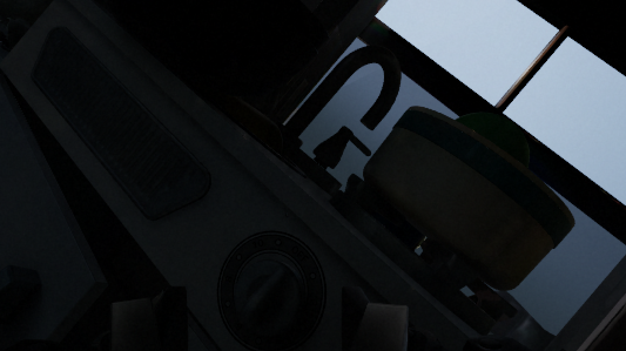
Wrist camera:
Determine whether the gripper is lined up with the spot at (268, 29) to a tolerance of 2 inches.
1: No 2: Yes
1
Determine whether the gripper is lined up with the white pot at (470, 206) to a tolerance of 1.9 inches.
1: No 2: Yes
1
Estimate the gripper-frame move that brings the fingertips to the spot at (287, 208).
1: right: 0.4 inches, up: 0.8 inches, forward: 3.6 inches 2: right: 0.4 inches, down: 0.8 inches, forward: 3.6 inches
1
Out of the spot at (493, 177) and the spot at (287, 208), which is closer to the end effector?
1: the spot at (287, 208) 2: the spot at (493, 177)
1
